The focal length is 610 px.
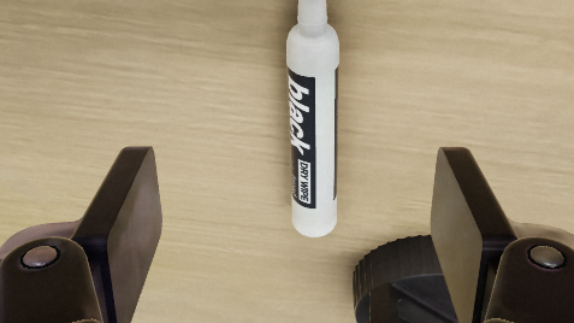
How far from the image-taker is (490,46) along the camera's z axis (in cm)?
19.9

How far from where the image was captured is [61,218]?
27.6 centimetres

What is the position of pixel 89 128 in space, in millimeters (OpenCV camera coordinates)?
(-75, -13, 234)

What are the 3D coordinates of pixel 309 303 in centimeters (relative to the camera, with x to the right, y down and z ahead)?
(1.2, 7.2, 32.1)

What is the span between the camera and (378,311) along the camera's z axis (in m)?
0.261

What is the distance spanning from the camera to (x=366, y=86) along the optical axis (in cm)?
21.3

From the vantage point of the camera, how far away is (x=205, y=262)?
297 mm

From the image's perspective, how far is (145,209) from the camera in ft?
0.406

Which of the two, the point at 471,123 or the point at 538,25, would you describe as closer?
the point at 538,25

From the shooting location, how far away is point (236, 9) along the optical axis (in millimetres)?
192

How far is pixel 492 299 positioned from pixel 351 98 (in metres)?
0.142

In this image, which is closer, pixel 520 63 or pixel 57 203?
pixel 520 63

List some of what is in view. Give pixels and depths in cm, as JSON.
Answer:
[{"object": "white marker", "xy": [319, 101], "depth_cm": 19.7}]

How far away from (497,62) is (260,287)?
0.549ft

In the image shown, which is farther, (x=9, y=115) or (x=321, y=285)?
(x=321, y=285)

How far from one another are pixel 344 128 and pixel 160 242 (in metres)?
0.110

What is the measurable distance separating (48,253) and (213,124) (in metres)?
0.143

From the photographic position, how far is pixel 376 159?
0.240 meters
